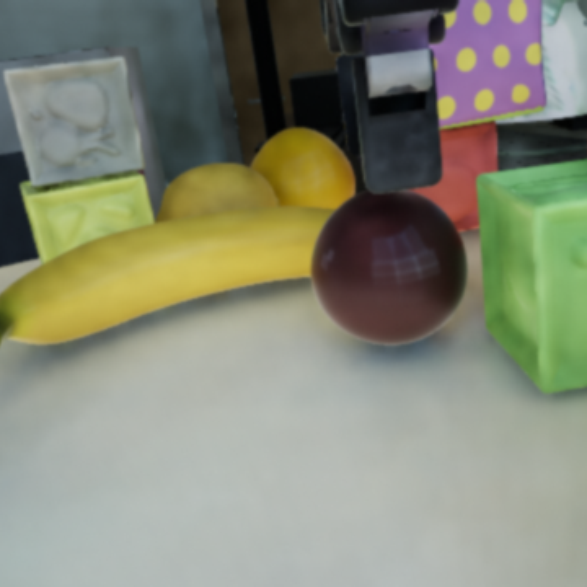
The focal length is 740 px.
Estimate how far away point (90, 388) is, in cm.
25.8
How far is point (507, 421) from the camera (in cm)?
20.1
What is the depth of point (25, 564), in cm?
16.8
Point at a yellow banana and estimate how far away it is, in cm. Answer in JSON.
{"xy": [51, 312], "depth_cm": 28.0}
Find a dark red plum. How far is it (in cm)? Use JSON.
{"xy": [410, 242], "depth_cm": 23.4}
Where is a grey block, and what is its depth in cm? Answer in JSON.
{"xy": [80, 136], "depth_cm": 35.8}
